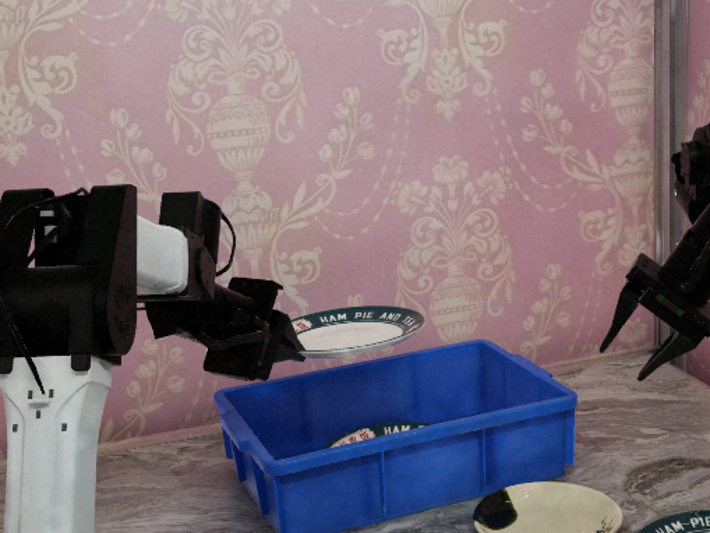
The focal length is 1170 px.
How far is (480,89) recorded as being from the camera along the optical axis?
1.56 meters

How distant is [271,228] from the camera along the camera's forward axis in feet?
5.00

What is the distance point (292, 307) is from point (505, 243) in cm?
31.1

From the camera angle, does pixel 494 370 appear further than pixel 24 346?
Yes

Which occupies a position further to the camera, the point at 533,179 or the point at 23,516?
the point at 533,179

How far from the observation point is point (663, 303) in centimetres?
112.9

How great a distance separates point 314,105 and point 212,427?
0.44 metres

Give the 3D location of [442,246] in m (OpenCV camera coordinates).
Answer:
(0.120, -0.028, 1.596)

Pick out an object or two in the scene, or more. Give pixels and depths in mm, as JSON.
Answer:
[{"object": "blue plastic bin", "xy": [267, 437], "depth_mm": 1416}, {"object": "white plate", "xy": [345, 336], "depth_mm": 1332}, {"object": "cream plate", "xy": [526, 528], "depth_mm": 1200}]

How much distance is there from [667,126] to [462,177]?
30.5cm

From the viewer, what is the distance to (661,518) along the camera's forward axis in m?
1.16

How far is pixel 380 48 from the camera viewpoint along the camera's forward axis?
4.957 feet

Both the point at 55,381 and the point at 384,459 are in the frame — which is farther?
the point at 384,459

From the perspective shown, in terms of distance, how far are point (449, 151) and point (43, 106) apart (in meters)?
0.52

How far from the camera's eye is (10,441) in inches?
30.59

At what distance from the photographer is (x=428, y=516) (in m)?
1.25

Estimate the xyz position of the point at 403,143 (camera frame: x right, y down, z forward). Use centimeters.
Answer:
(6.5, -16.4, 154.8)

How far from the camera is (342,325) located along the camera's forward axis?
1377 millimetres
